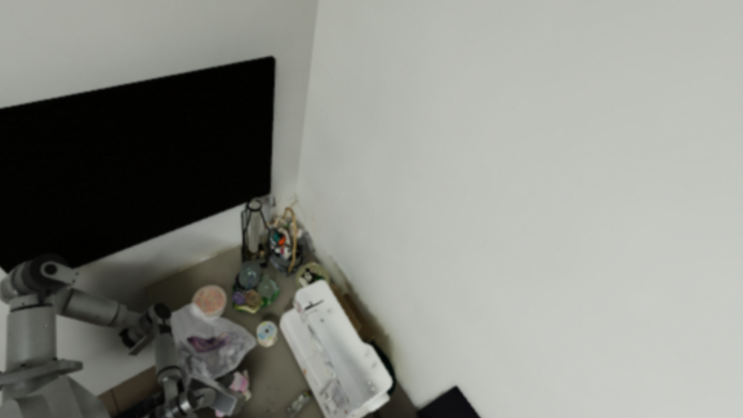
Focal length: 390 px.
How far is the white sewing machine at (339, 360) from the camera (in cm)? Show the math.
Physical size ≈ 40.2 cm
Endpoints: (302, 287), (366, 414)
Size in pixels = √((366 - 302)² + (414 - 287)²) = 142 px
Depth = focal length × physical size / size in pixels = 390 × 40.2 / 142 = 110.4 cm
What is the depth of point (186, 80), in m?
0.878
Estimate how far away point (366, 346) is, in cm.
110.2
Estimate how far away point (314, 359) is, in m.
1.247
